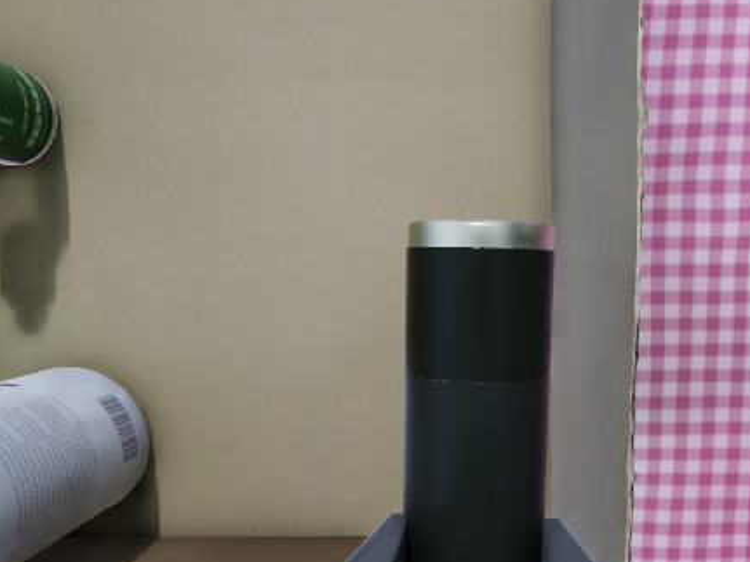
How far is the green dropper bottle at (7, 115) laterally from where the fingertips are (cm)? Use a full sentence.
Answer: The arm's lateral step to align the jaws with the green dropper bottle at (7, 115) is 13.8cm left.
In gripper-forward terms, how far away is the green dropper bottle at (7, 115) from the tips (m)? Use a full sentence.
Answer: Depth-wise, along the approach, the green dropper bottle at (7, 115) lies in front of the fingers by 0.127m.
